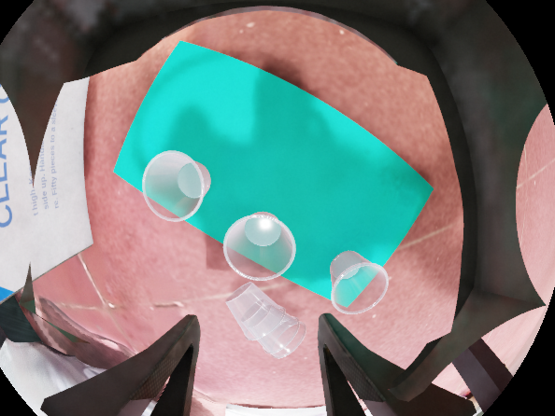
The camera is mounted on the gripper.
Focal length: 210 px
| forward distance from fingertips along the tool axis to the cup at x=249, y=240 | 7 centimeters |
| the clear cup at x=359, y=291 sideways distance from gripper | right: 8 centimeters |
| TCP correction for the cup at x=249, y=240 | left: 1 centimeter, then up: 1 centimeter |
| sideways alignment to the point at x=94, y=204 | left: 16 centimeters |
| fingertip-to-point at x=378, y=317 distance | 16 centimeters |
| range to the point at x=335, y=255 from gripper tips | 9 centimeters |
| up-down alignment to the point at x=94, y=204, tool frame | up: 3 centimeters |
| axial distance tip to the clear cup at x=359, y=291 | 4 centimeters |
